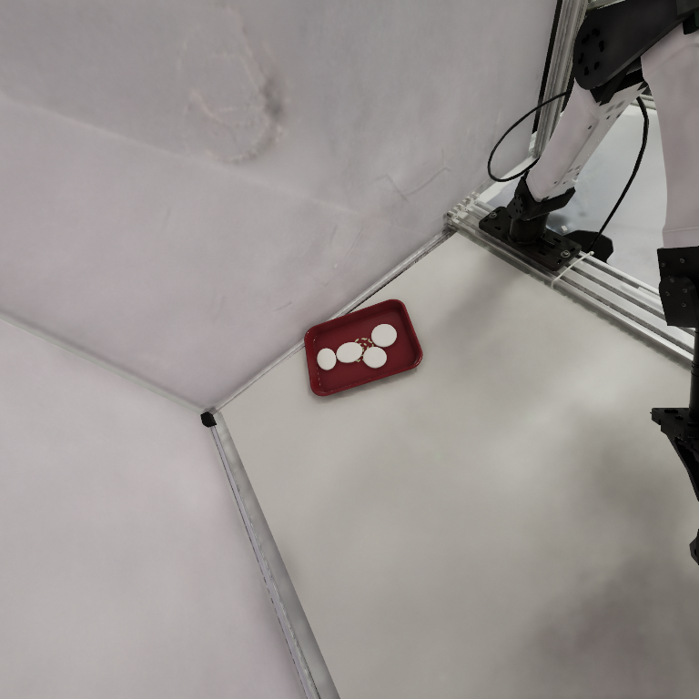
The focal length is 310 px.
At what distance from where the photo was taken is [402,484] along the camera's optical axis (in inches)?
20.97

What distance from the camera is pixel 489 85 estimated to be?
603 millimetres

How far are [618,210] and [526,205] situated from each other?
267 mm

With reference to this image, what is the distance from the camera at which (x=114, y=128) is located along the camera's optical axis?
14.05 inches

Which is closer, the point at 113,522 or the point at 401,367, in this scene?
the point at 113,522

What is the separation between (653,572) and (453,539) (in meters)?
0.240

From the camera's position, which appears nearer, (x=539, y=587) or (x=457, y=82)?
(x=539, y=587)

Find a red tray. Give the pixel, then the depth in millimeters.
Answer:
(363,322), 714 millimeters

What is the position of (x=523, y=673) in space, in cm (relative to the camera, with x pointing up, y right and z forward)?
(-40.1, 21.6, 39.0)

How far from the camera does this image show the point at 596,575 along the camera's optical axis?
412 mm

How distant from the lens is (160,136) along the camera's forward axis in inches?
15.10

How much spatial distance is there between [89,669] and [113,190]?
0.489 metres

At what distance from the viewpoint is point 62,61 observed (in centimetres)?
30.7

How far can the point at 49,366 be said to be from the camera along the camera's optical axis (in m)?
0.430

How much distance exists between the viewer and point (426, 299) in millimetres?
697

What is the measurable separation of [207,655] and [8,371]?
0.407 meters

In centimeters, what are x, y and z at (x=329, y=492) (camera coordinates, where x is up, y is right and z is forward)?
(-25.6, -3.5, 56.1)

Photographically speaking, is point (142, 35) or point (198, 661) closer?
point (142, 35)
